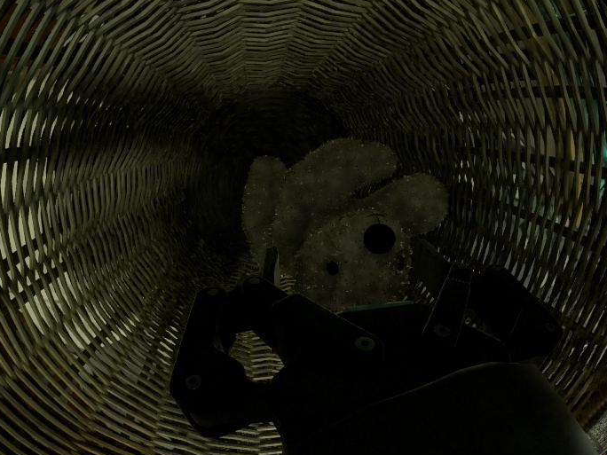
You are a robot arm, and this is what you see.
The distance from the camera to the surface at column 184, row 424 is 0.113 m.
Seen from the camera, the surface at column 265, row 397 lies at a depth of 0.065 m.
The distance between the lens and the woven basket near column 277, row 72 is 0.184 m.
The distance from the camera to the surface at column 208, row 92 is 0.168 m.
The nearer to the camera, of the surface at column 325, row 375 and the surface at column 290, row 202, is the surface at column 325, row 375.
The camera sees the surface at column 454, row 89 at a depth of 0.110 m.
Measured in 3D, the distance from the woven basket near column 277, row 72 to the surface at column 184, row 424 is 0.255 m.
